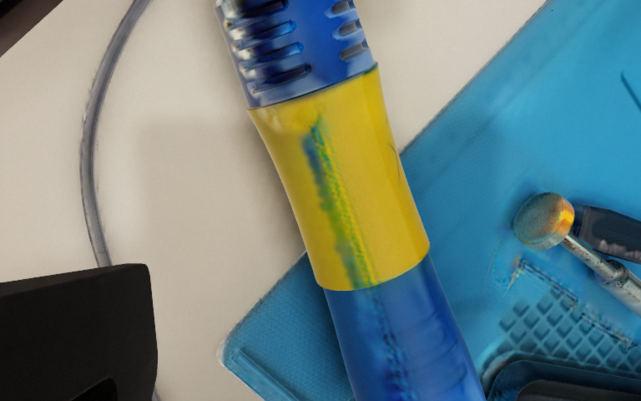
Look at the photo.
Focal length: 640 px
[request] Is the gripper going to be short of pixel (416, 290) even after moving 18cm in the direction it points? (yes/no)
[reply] no
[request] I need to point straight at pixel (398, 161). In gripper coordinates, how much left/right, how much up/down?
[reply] right: 1.2cm / down: 1.3cm
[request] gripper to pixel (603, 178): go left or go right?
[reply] right
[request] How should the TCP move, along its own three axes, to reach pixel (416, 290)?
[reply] right: 1.8cm / down: 4.8cm / forward: 9.7cm
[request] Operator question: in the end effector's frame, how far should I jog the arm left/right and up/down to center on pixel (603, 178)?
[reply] right: 9.9cm / down: 3.7cm
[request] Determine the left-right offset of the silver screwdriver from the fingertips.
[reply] right: 6.8cm
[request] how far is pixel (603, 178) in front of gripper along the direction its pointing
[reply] ~16.8cm
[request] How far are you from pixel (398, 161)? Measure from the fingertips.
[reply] ~10.9cm
